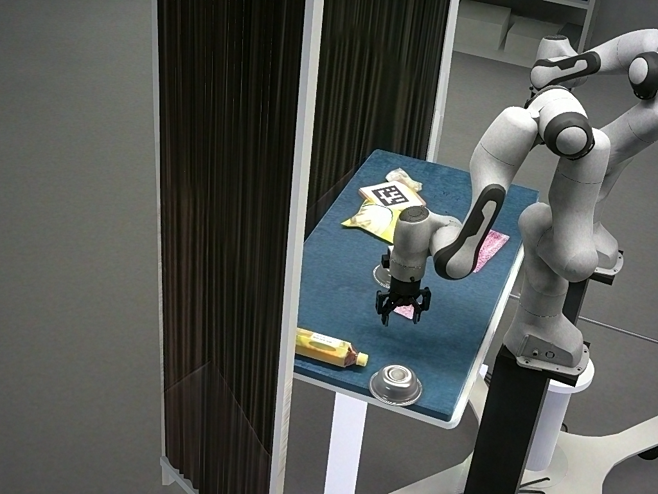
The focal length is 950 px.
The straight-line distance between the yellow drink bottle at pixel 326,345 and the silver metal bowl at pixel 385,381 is 0.18 m.
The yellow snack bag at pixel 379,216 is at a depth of 2.92 m.
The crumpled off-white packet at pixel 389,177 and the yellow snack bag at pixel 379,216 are 0.30 m apart.
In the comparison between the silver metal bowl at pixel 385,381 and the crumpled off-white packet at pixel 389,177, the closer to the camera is the silver metal bowl.
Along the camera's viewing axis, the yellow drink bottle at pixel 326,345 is 2.39 m out.
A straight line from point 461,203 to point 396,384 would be 0.97 m long.
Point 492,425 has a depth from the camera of 2.62 m.
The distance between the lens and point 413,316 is 2.47 m.
